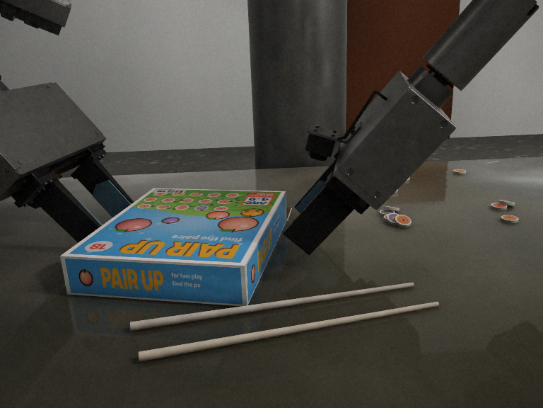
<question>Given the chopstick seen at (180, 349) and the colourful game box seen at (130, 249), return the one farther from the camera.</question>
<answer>the colourful game box</answer>
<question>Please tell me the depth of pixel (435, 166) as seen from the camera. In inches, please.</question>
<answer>~30.0 in</answer>
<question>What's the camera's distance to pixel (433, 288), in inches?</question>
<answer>~16.1 in</answer>
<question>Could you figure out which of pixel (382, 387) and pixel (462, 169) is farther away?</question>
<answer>pixel (462, 169)</answer>
